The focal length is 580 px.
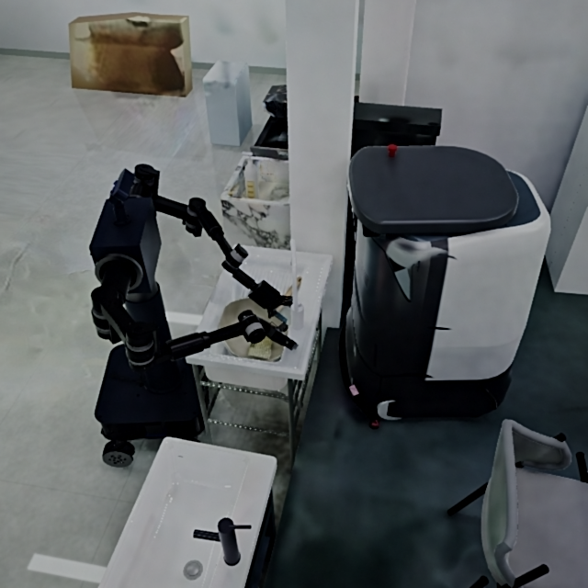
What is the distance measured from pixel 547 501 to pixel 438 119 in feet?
5.135

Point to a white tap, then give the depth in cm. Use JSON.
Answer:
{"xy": [299, 310], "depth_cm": 229.0}

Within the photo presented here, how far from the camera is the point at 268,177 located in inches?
130.61

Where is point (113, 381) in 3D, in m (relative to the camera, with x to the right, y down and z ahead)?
(-0.859, 0.417, 2.779)

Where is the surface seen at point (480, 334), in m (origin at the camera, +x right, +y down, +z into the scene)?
(0.713, 0.157, 2.239)

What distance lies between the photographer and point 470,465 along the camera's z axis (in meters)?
2.431

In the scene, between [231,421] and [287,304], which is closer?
[287,304]

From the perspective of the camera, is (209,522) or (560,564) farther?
(209,522)

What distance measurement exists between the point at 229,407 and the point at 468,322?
1353mm

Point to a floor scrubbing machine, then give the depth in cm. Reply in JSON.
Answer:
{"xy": [424, 322], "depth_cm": 218.2}

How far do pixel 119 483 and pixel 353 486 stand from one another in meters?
1.095

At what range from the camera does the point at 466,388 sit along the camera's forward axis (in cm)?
243.8

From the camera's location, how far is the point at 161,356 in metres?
1.802

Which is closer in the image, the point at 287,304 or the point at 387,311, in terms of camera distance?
the point at 387,311

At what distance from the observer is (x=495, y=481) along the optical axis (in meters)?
1.769

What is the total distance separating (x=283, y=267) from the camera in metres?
2.681

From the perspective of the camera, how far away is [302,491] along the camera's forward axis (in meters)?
2.357

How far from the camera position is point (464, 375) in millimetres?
2387

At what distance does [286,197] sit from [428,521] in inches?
70.77
